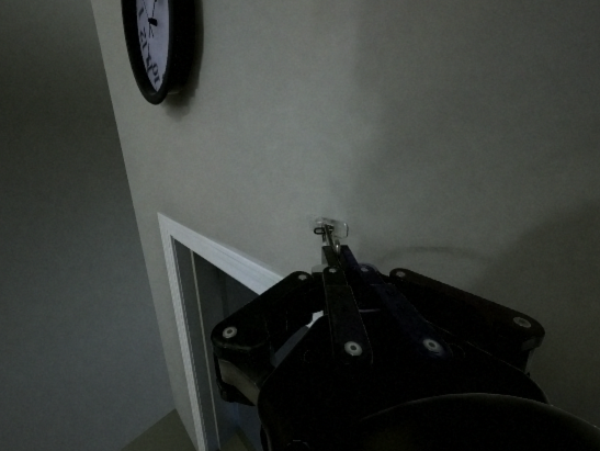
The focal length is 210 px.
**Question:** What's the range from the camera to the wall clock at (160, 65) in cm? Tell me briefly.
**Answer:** Around 37.2 cm.

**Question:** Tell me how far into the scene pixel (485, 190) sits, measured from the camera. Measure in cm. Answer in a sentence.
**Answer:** I'd estimate 13.4 cm.

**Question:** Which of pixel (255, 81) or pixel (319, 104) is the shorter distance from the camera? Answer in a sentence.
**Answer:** That would be pixel (319, 104).

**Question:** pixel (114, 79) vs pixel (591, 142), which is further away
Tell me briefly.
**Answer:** Pixel (114, 79).

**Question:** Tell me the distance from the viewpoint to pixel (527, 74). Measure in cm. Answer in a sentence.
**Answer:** I'd say 11.3 cm.

